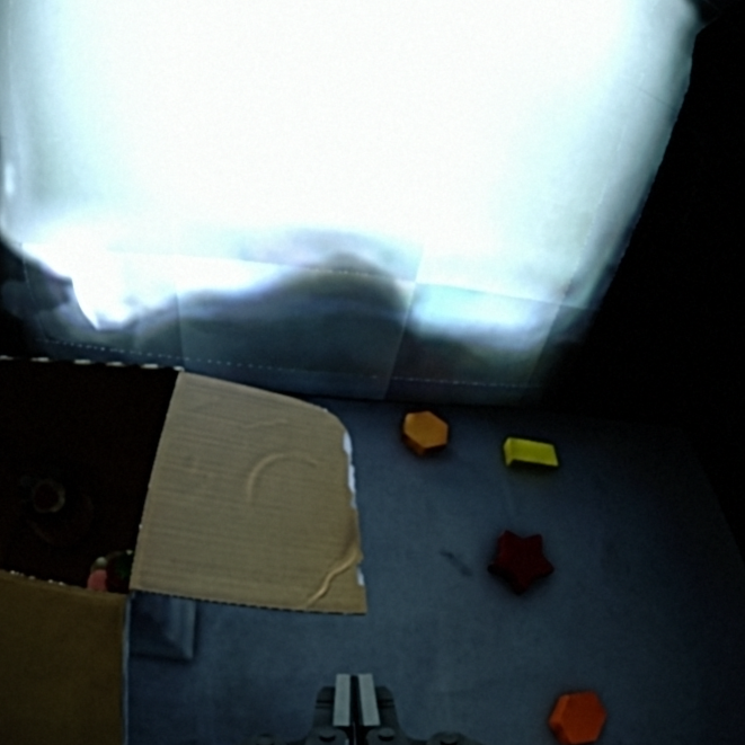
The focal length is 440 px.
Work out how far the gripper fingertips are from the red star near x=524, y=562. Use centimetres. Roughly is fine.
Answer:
roughly 27 cm
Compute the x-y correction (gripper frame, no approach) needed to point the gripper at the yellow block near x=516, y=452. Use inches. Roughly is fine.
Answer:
right by 7 in / up by 3 in
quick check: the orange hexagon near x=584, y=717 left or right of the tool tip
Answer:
right
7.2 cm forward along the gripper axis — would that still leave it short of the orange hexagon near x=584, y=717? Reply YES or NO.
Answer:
YES
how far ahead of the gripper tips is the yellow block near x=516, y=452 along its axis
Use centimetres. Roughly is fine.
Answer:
roughly 30 cm
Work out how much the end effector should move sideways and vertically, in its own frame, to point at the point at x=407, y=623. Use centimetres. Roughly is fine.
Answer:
right by 5 cm / down by 5 cm
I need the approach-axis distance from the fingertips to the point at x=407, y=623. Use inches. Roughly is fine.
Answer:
roughly 7 in
